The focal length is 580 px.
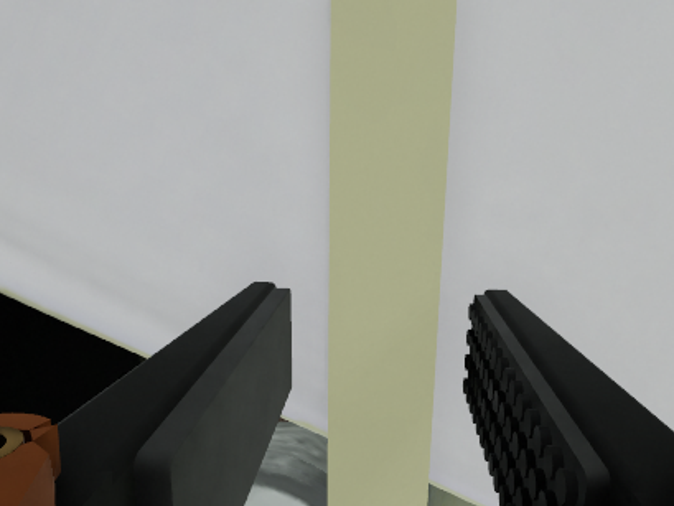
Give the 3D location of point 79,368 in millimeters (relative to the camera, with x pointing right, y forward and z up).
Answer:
(-220, 506, -102)

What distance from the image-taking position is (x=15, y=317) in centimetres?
50.3

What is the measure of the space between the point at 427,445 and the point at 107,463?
0.333ft

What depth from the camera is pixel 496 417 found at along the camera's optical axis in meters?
0.079

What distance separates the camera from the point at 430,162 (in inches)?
4.82

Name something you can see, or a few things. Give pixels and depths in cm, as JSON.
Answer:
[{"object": "cream strip", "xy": [393, 109], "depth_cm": 12.1}]

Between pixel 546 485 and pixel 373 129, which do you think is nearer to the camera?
pixel 546 485

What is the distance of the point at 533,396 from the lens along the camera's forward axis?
0.061 metres

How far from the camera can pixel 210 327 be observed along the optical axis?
80mm

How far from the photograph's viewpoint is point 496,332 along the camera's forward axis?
0.083 metres

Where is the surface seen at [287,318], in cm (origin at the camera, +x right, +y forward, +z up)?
(-0.9, 10.4, -1.2)

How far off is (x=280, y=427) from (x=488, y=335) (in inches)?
33.93

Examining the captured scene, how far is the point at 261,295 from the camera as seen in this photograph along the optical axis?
0.099 meters

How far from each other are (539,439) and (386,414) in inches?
3.20

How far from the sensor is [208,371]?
6.6 centimetres

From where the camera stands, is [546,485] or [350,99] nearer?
[546,485]

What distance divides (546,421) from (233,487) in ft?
0.121
